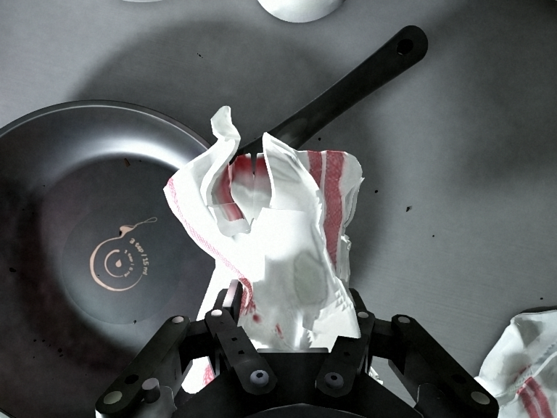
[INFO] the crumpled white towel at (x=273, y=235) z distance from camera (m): 0.152
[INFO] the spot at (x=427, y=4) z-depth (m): 0.350
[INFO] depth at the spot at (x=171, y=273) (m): 0.342
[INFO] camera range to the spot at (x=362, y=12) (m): 0.351
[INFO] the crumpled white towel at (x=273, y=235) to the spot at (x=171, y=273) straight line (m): 0.227
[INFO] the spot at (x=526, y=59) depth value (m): 0.348
